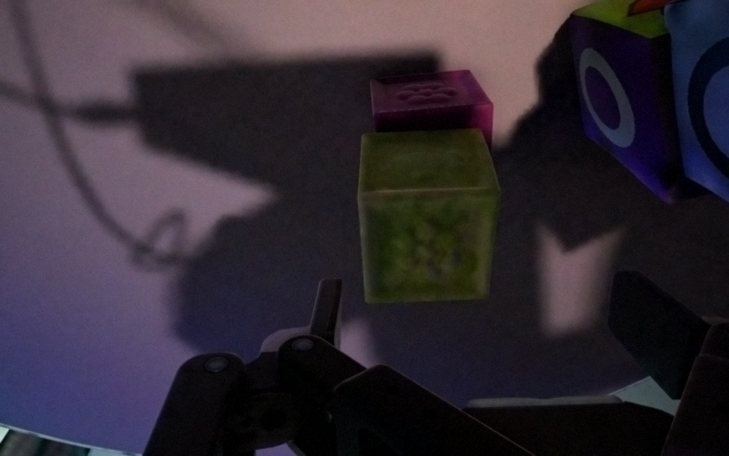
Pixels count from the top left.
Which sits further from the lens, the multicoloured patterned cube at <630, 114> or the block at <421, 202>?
the multicoloured patterned cube
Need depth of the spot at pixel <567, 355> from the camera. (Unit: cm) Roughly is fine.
about 39cm
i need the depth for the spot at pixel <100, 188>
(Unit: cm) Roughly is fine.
about 30cm
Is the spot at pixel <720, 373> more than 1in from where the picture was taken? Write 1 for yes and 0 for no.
1
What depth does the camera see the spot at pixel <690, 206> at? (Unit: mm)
about 313mm
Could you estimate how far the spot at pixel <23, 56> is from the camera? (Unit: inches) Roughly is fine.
about 10in
